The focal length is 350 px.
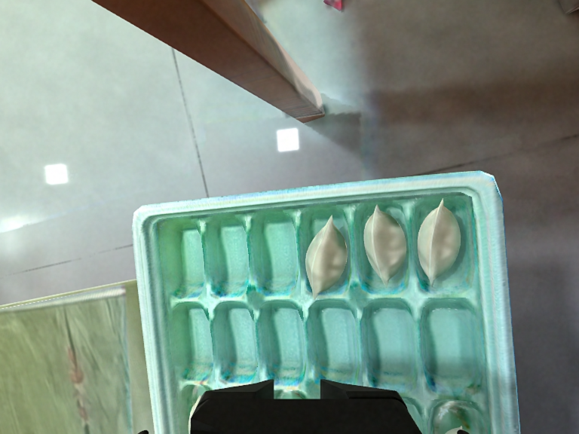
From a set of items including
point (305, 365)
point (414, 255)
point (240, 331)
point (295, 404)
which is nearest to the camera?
point (295, 404)

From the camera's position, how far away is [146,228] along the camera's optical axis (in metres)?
0.248

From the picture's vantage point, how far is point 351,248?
0.739 feet

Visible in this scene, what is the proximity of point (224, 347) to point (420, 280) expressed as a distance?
15.1 centimetres

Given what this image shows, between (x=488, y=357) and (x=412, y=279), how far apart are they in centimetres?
5.9

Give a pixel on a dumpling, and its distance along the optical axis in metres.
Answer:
(387, 242), 0.210 metres

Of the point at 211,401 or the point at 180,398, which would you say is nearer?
the point at 211,401

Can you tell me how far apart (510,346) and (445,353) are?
1.76 inches

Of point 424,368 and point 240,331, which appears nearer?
point 424,368

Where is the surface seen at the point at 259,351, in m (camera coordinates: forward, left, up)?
(0.246, 0.021, -0.095)

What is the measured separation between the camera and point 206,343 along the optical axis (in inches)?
10.71

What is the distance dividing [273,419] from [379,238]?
12.6 cm

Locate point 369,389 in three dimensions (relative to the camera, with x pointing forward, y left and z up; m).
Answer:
(0.127, -0.029, -0.063)

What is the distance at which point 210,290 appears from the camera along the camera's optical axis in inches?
9.89

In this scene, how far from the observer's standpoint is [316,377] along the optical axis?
0.238 meters

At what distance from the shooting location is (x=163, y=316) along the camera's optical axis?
0.257m

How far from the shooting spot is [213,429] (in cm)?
10.6

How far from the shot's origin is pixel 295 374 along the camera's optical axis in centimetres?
24.9
